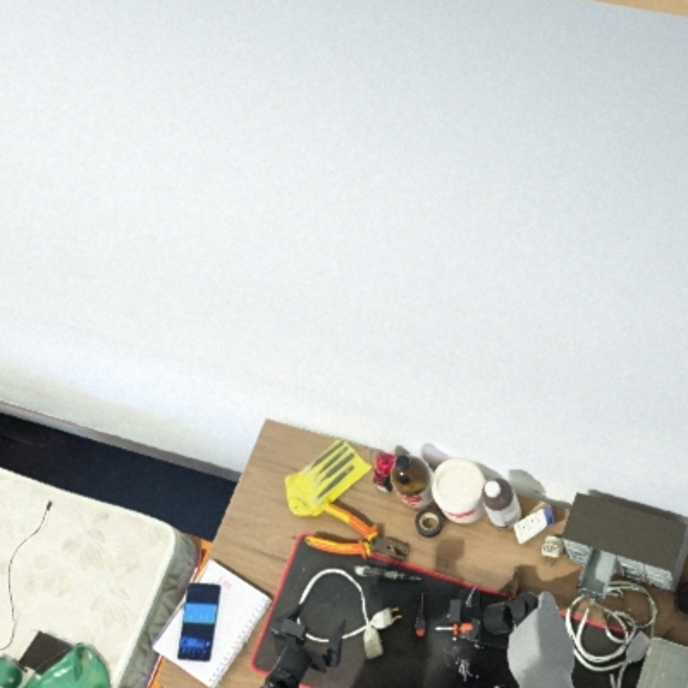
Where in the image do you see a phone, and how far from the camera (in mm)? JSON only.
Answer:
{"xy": [200, 638], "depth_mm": 3240}

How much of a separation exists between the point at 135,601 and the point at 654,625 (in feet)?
4.01

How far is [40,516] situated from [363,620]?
3.133 ft

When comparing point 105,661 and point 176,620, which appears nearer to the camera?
point 176,620

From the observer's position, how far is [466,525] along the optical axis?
3222 mm

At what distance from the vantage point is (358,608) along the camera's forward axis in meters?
3.21

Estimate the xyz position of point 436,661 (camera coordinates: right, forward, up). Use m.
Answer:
(0.185, 3.128, -0.637)

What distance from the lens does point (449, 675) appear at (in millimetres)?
3111

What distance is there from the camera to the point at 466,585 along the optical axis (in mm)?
3172

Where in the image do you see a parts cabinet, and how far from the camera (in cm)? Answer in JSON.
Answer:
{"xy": [626, 540], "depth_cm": 297.4}

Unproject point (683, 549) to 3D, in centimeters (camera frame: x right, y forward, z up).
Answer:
(65.9, 300.9, -39.9)

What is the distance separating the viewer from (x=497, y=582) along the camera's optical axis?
3.16m

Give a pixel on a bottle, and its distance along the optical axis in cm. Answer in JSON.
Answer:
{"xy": [497, 494], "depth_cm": 304.0}

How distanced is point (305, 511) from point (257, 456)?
173 mm

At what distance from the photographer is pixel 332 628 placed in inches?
126.13

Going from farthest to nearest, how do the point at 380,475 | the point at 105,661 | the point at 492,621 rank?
1. the point at 105,661
2. the point at 380,475
3. the point at 492,621

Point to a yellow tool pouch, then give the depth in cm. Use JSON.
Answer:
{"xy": [319, 489], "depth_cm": 332.4}

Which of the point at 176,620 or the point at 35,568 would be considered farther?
the point at 35,568

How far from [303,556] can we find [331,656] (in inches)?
16.30

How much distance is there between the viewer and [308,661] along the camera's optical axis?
9.431ft

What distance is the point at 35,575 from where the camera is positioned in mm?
3689
